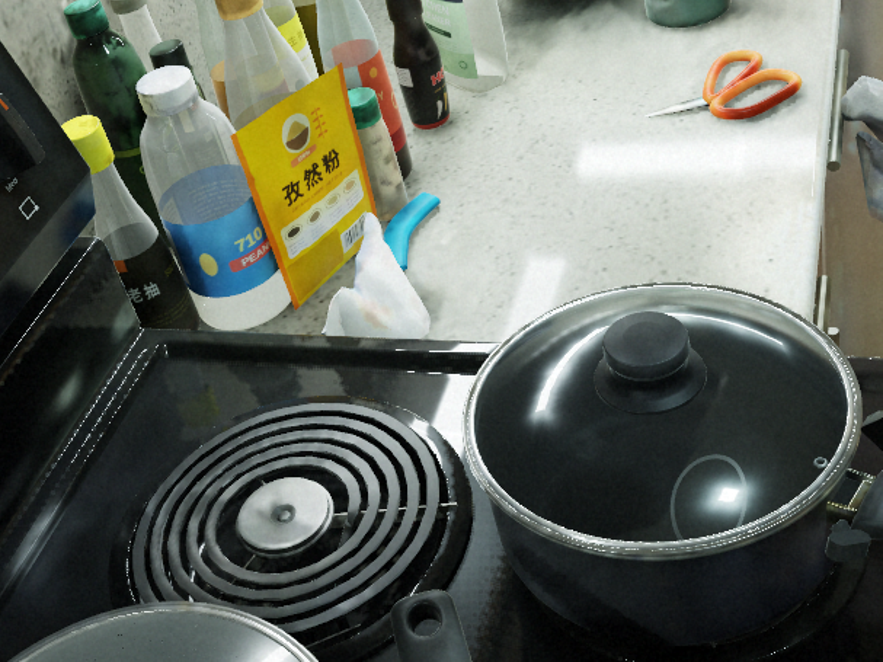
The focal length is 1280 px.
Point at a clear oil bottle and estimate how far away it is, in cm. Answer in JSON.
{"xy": [208, 239], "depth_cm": 98.2}
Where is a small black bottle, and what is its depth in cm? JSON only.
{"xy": [413, 85], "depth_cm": 117.8}
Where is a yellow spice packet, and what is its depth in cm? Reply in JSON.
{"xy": [297, 198], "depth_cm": 100.7}
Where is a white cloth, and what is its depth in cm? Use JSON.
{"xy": [383, 301], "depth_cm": 97.8}
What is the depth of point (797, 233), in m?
0.958
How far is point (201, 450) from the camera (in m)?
0.839
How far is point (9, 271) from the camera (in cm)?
80.0
